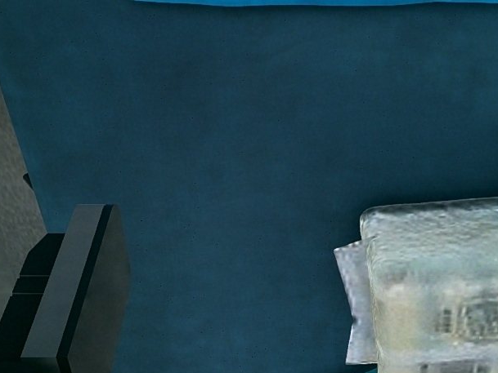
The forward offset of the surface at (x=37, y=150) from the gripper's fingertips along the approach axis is 9.6 inches.
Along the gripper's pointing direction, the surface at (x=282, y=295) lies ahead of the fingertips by 9.7 inches.
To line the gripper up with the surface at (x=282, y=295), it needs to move 0.7 inches to the left.
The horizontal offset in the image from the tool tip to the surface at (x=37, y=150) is 6.3 inches to the left.
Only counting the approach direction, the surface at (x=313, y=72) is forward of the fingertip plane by 9.5 inches.
